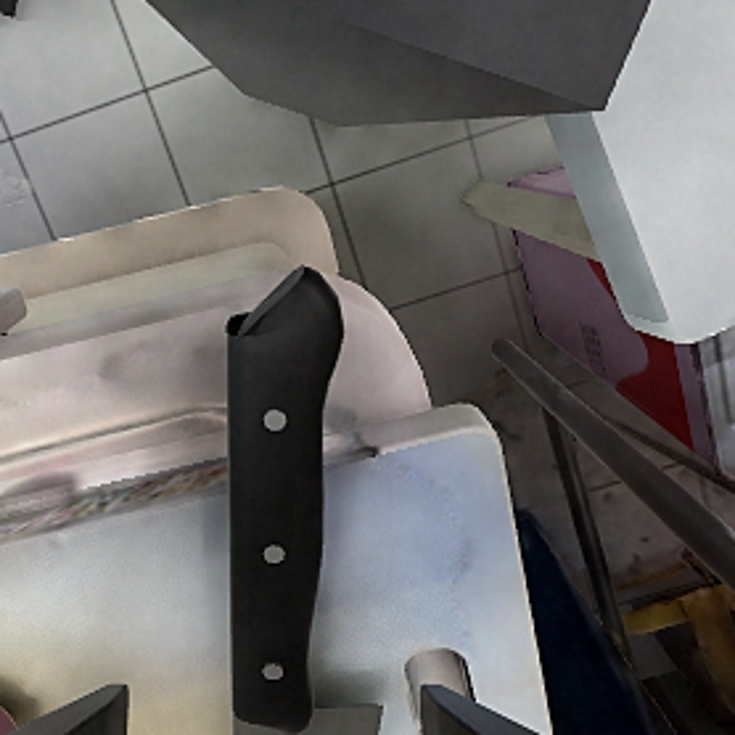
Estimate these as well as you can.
Any idea how far the knife seen at (278, 561) is from the surface at (569, 649)?
Options: 156.5 centimeters | 36.6 centimeters | 75.7 centimeters | 17.7 centimeters
75.7 centimeters
Any idea how far the surface at (154, 672) is from the surface at (688, 442)?
Options: 191.1 centimeters | 29.2 centimeters | 54.7 centimeters | 102.2 centimeters
54.7 centimeters
Any idea how far the surface at (30, 477) is from the surface at (374, 612)?
Options: 10.6 centimeters | 7.3 centimeters
10.6 centimeters
Any idea how far the surface at (189, 516) is from the surface at (731, 411)?
Options: 52.5 centimeters | 86.6 centimeters | 31.8 centimeters
52.5 centimeters
